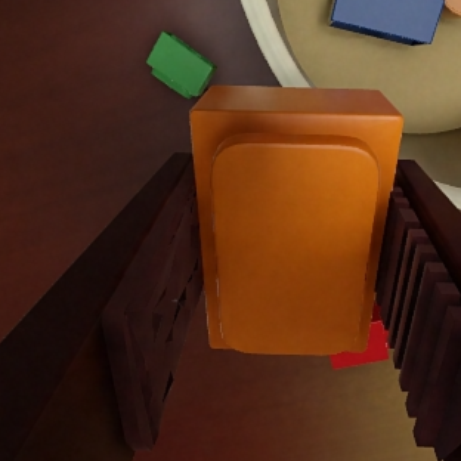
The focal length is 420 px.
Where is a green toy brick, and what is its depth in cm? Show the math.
Position in the image: (189, 82)
Edge pixels: (166, 84), (191, 48)
Size in the image = √((191 - 166)² + (84 - 48)²) = 44 px
Actual size ≈ 2.4 cm
Depth = focal length × actual size / size in the image = 420 × 2.4 / 44 = 22.9 cm
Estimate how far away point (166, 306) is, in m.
0.052
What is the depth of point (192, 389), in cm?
33.4
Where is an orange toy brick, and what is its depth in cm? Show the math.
Position in the image: (309, 269)
Edge pixels: (289, 354), (297, 87)
Size in the image = √((297 - 289)² + (354 - 87)²) = 267 px
Actual size ≈ 4.8 cm
Depth = focal length × actual size / size in the image = 420 × 4.8 / 267 = 7.6 cm
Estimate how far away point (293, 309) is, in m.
0.073
